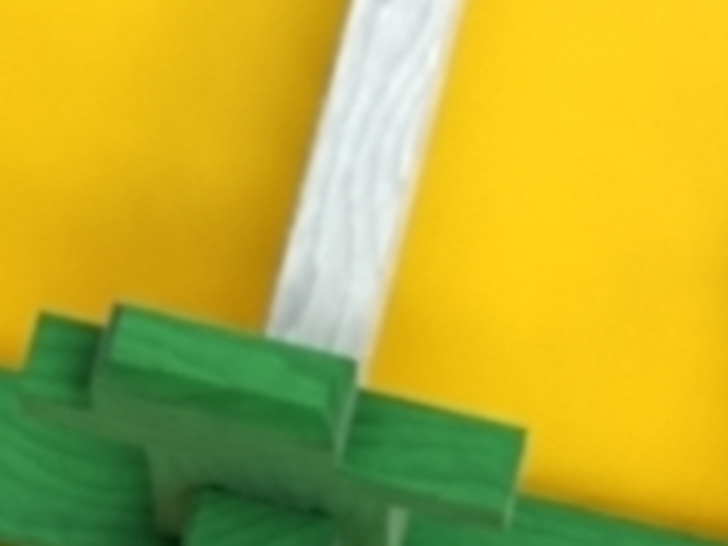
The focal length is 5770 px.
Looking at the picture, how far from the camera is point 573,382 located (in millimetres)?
1089

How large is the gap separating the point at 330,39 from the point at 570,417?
88 mm

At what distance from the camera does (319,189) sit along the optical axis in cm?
104.3

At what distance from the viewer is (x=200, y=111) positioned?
1.106 m

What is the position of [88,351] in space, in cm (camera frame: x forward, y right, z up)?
(100.3, -4.8, -1.4)

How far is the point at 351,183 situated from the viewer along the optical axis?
1043mm

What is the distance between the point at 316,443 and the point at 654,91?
0.503 ft

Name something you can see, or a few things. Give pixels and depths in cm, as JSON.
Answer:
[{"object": "green trestle", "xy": [411, 521], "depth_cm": 106.6}]

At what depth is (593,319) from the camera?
1.092 meters

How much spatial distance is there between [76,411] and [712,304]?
149mm

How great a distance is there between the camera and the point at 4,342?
109.2 cm

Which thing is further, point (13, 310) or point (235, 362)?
point (13, 310)

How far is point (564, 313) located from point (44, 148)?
105 mm

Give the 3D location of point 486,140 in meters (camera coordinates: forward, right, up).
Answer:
(1.104, 0.023, 0.025)

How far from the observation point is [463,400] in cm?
108.8

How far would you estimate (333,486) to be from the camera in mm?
1006
